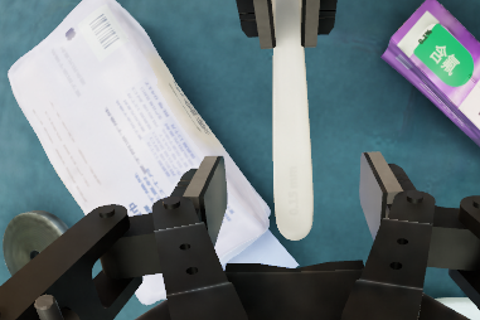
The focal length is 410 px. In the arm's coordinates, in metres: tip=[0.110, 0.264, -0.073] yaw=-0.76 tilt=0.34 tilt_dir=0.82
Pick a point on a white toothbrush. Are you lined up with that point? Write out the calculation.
White toothbrush: pixel (287, 57)
Where the gripper would land: (293, 178)
Offset right in the picture: about -0.001 m
Offset up in the picture: about 0.049 m
Picture right, in the arm's axes = (cos(yaw), sin(yaw)) = (cos(-0.76), sin(-0.76)) = (0.725, -0.689)
Picture up, in the arm's axes = (-sin(yaw), cos(yaw)) = (0.689, 0.725)
Move = offset right * picture right + offset up * picture up = -0.001 * (0.725, -0.689) + 0.049 * (0.689, 0.725) = (0.033, 0.036) m
Goal = tip + move = (0.110, 0.264) + (0.033, 0.036) = (0.143, 0.300) m
Length of the move = sqrt(0.033^2 + 0.036^2) = 0.049 m
Lined up (within 0.02 m)? 0.049 >= 0.02, so no
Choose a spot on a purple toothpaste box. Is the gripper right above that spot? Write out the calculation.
Purple toothpaste box: pixel (469, 81)
Where the gripper would land: (293, 178)
Offset right in the picture: about 0.139 m
Offset up in the picture: about 0.056 m
Picture right, in the arm's axes = (cos(yaw), sin(yaw)) = (cos(-0.76), sin(-0.76)) = (0.725, -0.689)
Picture up, in the arm's axes = (-sin(yaw), cos(yaw)) = (0.689, 0.725)
Move = offset right * picture right + offset up * picture up = 0.139 * (0.725, -0.689) + 0.056 * (0.689, 0.725) = (0.139, -0.055) m
Goal = tip + move = (0.110, 0.264) + (0.139, -0.055) = (0.249, 0.209) m
Length of the move = sqrt(0.139^2 + (-0.055)^2) = 0.149 m
Lined up (within 0.02 m)? 0.149 >= 0.02, so no
